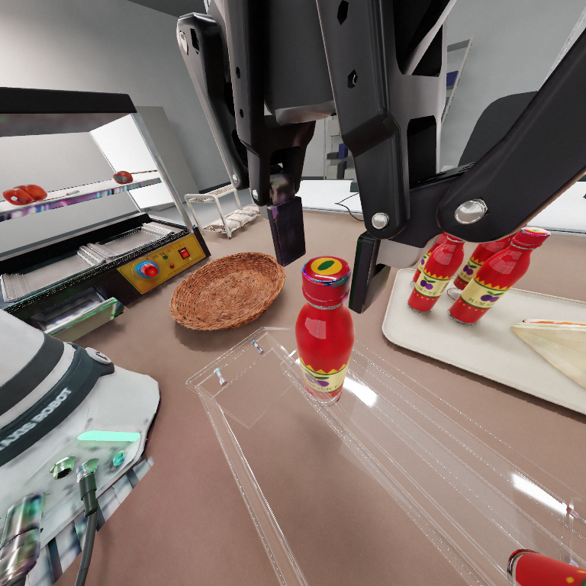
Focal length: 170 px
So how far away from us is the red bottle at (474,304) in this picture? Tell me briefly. 0.315 m from the camera.
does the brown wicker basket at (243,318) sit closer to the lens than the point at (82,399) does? No
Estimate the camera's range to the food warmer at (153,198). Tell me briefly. 0.590 m from the camera.
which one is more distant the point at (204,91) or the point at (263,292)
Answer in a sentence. My answer is the point at (263,292).
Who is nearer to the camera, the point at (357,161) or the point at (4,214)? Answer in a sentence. That's the point at (357,161).
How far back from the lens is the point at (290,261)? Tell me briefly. Estimated at 0.117 m.
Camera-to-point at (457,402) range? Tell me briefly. 0.261 m.
